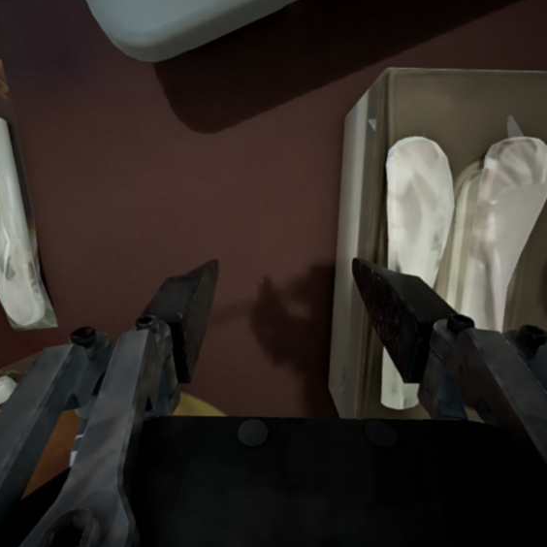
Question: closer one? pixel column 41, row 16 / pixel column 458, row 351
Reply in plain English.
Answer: Pixel column 458, row 351 is closer.

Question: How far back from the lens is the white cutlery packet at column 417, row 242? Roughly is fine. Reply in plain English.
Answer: About 6 inches.

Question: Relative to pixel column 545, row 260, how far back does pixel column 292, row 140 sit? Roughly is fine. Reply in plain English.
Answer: Roughly 2 inches.

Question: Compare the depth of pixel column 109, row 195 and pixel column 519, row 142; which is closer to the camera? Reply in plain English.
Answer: Looks like pixel column 519, row 142.

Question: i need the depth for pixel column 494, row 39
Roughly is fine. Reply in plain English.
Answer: It's about 9 inches away.

